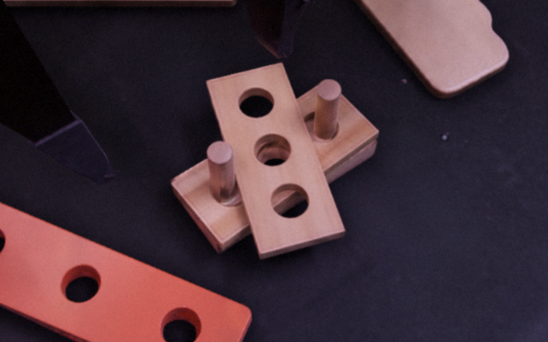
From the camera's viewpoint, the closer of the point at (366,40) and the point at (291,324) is the point at (291,324).
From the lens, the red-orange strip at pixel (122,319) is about 22.6 cm away.
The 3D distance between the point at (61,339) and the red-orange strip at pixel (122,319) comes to 2.5 cm.
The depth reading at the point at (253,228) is 23.0 cm.
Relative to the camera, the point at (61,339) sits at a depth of 23.5 cm.
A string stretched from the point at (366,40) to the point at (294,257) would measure 9.9 cm.
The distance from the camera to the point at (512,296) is 24.2 cm.
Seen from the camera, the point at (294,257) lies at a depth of 24.8 cm.
